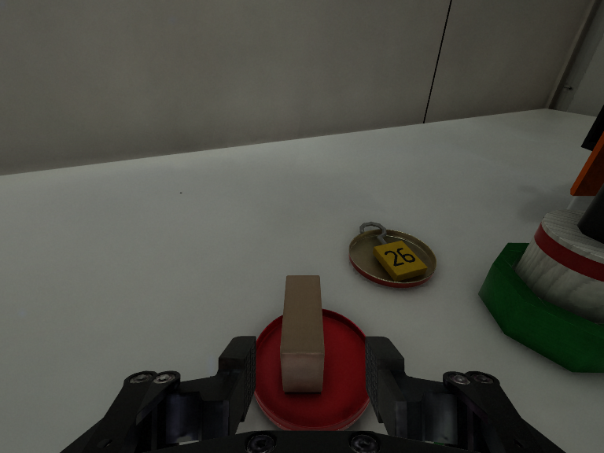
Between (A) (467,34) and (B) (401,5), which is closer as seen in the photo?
(B) (401,5)

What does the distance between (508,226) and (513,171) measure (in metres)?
0.17

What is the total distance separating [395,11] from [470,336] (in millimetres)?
525

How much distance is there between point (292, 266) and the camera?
214mm

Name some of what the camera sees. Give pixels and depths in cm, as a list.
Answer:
- yellow tag [399,252]: 21.2 cm
- light brown block [307,296]: 13.3 cm

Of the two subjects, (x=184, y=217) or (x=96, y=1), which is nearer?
(x=184, y=217)

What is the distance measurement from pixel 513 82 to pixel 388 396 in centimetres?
85.5

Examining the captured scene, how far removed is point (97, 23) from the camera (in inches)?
13.17

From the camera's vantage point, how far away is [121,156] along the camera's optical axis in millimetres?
412

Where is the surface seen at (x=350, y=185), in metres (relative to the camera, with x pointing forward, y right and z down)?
(0.337, 0.059, -0.050)

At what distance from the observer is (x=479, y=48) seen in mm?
569

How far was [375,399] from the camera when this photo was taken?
0.271 feet

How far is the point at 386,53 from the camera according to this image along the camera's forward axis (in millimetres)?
495

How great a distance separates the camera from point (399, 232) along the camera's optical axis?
24.1 cm

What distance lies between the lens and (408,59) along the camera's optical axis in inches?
20.38

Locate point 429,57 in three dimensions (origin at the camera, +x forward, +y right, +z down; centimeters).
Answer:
(53.2, 24.5, -32.6)

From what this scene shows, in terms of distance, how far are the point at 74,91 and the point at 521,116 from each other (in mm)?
879
